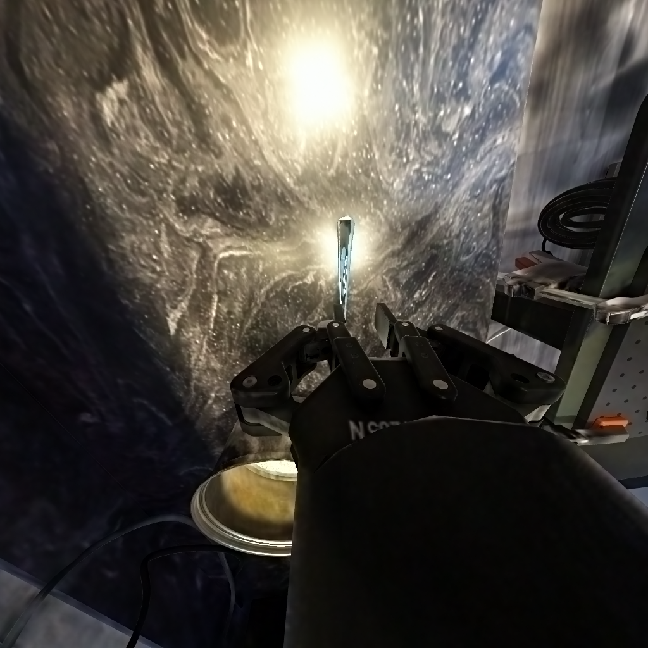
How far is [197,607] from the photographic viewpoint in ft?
1.450

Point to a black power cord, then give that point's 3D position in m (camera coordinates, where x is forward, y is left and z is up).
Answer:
(140, 626), at (0.246, 0.223, -0.367)

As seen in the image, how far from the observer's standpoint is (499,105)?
0.530 ft

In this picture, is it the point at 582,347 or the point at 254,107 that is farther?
the point at 582,347

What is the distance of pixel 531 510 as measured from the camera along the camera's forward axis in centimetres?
2.7

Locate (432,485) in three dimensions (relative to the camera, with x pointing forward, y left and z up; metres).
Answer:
(0.032, -0.017, -0.025)

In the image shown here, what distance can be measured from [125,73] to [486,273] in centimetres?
35.0

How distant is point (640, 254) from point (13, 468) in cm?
74.6

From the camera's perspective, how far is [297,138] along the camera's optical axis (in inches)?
6.53

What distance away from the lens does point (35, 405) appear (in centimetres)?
26.2

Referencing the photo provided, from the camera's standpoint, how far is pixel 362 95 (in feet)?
0.514

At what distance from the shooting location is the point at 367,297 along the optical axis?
0.221m

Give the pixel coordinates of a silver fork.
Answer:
(349,225)

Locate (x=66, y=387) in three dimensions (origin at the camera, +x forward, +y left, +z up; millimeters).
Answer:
(256, 327, -81)

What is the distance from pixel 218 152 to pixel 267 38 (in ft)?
0.263

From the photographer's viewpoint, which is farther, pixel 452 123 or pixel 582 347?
pixel 582 347

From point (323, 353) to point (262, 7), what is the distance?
23.8cm

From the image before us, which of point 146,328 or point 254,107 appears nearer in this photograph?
point 254,107

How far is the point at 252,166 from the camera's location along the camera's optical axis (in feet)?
0.565
